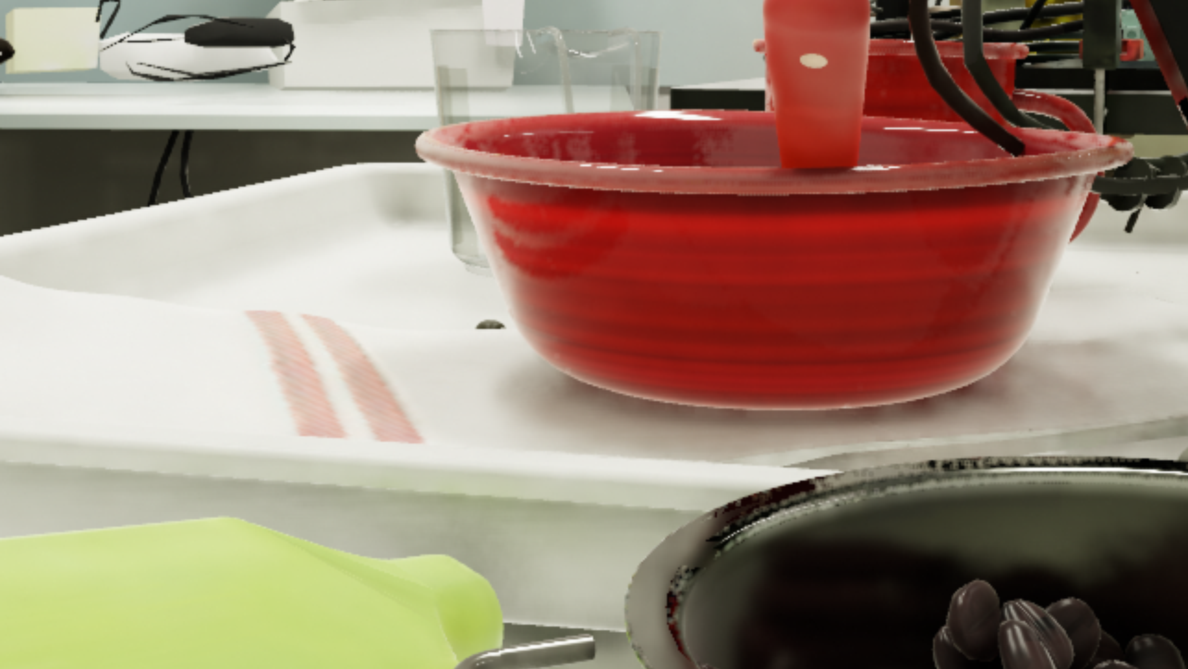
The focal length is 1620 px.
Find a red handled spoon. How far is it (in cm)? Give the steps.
Pixel: (815, 108)
Edge pixels: (768, 66), (866, 66)
Size in pixels = 866 - 768 = 98 px
Actual size ~ 1.7 cm
Distance from the camera = focal length * actual size / size in pixels = 1620 * 1.7 / 98 = 28.1 cm
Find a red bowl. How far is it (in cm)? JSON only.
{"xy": [662, 267], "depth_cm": 31.9}
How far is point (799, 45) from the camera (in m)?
0.264
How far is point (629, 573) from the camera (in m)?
0.232
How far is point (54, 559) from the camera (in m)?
0.164
